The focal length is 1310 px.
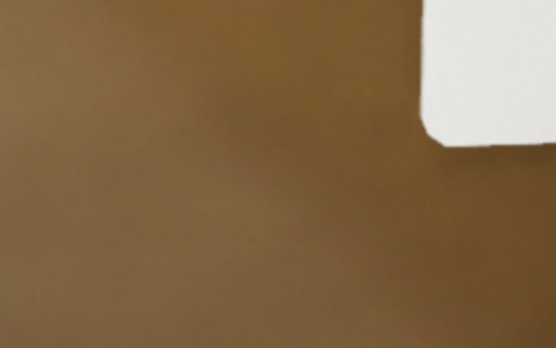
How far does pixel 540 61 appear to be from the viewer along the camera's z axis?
16.1 centimetres

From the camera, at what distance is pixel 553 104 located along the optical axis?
0.540 ft

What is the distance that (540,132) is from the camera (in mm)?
166

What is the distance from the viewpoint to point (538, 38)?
0.160 m

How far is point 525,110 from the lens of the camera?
6.47 inches

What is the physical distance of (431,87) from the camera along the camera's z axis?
0.160 meters

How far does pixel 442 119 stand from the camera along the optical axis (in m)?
0.163

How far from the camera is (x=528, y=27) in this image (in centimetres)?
15.9
